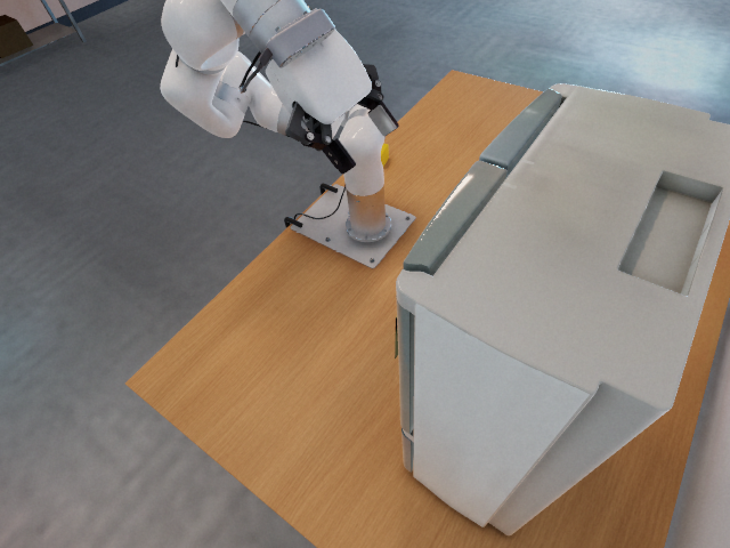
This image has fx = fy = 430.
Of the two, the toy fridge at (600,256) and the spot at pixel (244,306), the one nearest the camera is the toy fridge at (600,256).
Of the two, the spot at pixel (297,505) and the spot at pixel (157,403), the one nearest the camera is the spot at pixel (297,505).
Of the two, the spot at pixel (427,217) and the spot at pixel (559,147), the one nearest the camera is the spot at pixel (559,147).
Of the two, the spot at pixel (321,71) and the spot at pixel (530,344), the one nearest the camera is the spot at pixel (530,344).
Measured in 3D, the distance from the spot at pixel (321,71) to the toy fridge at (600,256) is 36.5 cm.
